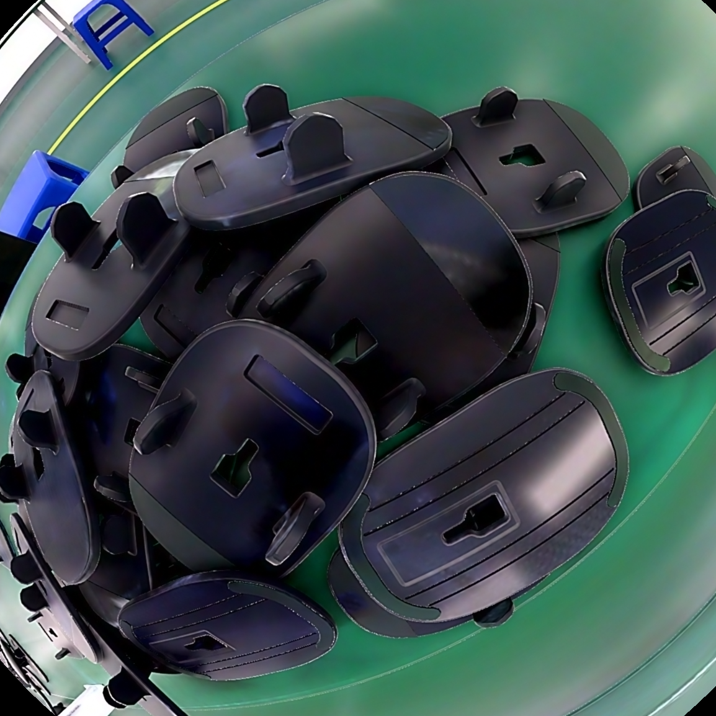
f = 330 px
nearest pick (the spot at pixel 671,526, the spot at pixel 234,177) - the spot at pixel 234,177
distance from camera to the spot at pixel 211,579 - 10.8 cm
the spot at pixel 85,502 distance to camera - 11.0 cm
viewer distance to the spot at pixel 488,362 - 11.7 cm
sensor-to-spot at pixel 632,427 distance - 13.7 cm
